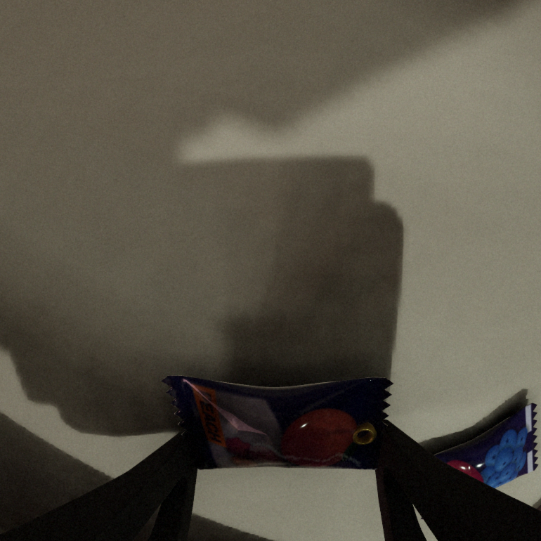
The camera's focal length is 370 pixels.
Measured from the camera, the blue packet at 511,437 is 106mm away.
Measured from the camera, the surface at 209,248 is 101mm away.
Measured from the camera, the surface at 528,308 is 101mm away.
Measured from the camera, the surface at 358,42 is 81mm away.
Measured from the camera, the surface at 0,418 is 129mm away.
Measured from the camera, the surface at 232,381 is 114mm away.
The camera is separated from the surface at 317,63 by 84mm.
